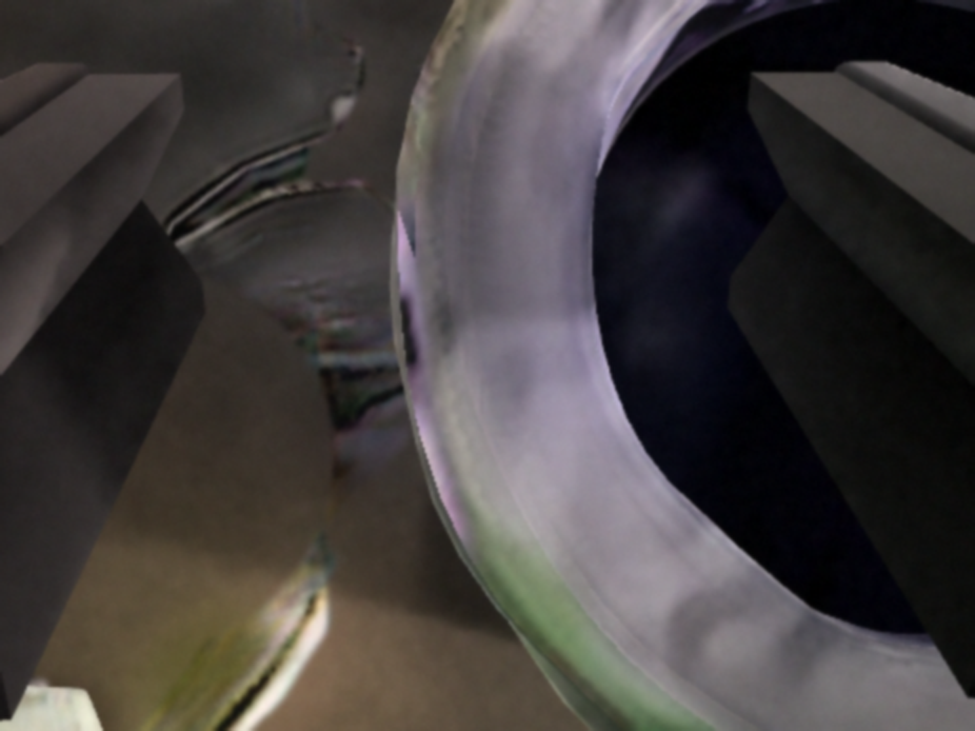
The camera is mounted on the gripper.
> The surface at 555,21 is the target. How far do I shift sideways and vertically to align? [inches]
0.4 inches right and 0.5 inches up.
> How far laterally do the gripper fingers have to travel to be aligned with the surface at 206,162? [inches]
2.2 inches left.
> Estimate the left/right move needed to align the gripper with the surface at 383,446. [inches]
0.6 inches left.
> tcp to the surface at 206,162 along the approach axis, how far
[inches]
6.3 inches.
> Along the line the hand is pointing, how far ahead of the fingertips does the surface at 555,21 lie? [inches]
0.7 inches.
> Along the approach axis only, how far from the fingertips to the surface at 383,446? [inches]
4.9 inches.
